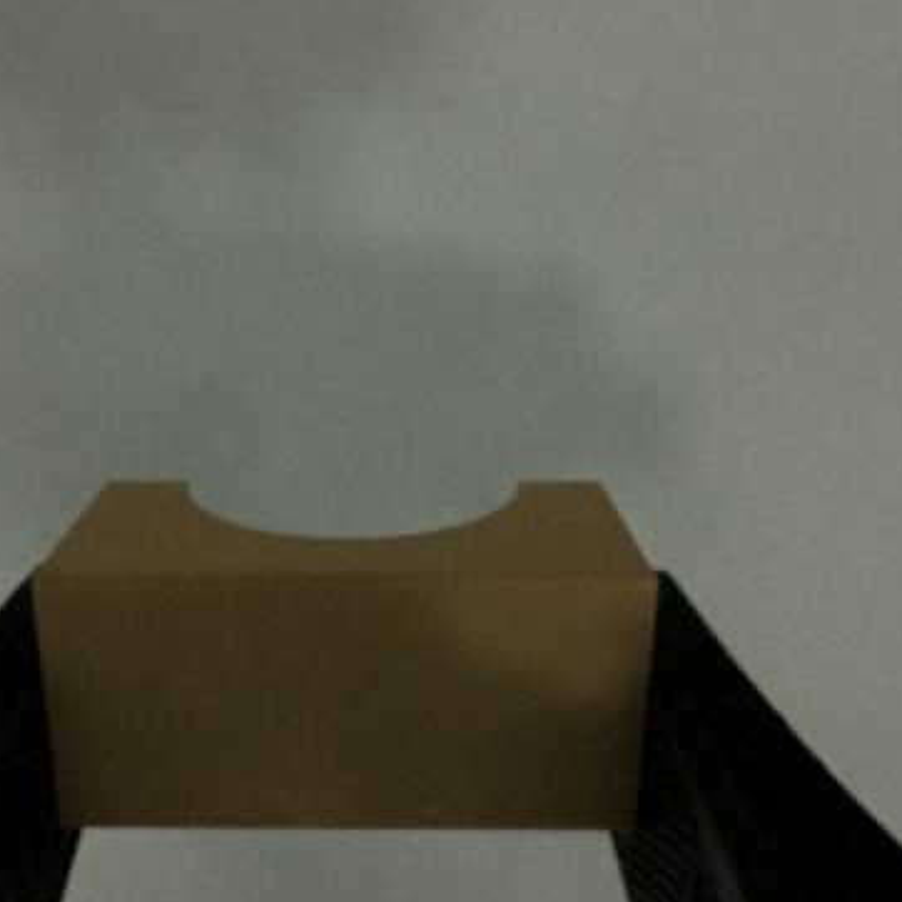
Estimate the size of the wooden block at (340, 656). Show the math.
True size ≈ 5.8 cm
Endpoints: (39, 656), (650, 656)
Size in pixels = 650 - 39 = 611 px
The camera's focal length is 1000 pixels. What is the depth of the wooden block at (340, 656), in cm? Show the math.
Depth = focal length * true size / size in pixels = 1000 * 5.8 / 611 = 9.5 cm
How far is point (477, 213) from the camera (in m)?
0.181
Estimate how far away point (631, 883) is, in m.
0.104
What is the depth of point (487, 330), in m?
0.192
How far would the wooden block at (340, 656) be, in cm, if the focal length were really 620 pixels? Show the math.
Depth = focal length * true size / size in pixels = 620 * 5.8 / 611 = 5.9 cm
